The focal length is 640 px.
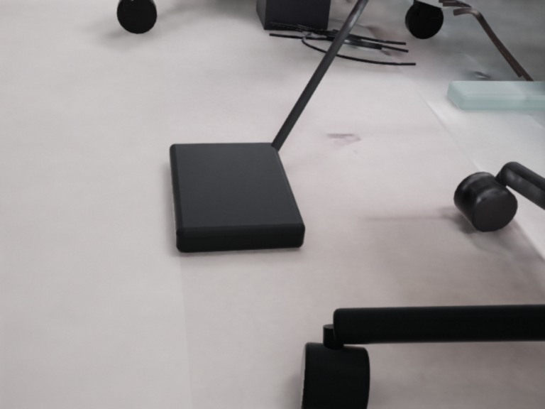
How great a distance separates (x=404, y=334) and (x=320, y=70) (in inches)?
19.48

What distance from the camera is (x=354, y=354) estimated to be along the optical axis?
54.0 cm

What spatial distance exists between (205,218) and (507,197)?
1.213 feet

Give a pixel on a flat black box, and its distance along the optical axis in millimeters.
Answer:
(221, 177), 807 millimeters

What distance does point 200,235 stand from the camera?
2.339 feet

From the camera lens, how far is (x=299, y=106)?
35.64 inches

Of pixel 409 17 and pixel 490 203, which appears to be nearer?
pixel 490 203

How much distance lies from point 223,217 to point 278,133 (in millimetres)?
205

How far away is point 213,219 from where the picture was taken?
28.72 inches

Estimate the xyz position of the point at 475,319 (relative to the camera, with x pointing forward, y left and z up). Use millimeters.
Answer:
(526, -166, -94)

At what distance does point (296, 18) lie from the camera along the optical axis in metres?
1.391

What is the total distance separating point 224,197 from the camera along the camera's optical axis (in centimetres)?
77.0

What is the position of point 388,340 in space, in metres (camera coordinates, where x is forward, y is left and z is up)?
(0.536, -0.097, -0.113)

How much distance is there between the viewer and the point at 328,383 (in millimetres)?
524

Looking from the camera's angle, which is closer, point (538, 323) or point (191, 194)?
point (538, 323)

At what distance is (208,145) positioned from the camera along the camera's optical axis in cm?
87.5

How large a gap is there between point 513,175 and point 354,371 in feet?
1.231

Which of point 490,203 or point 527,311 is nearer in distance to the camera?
point 527,311
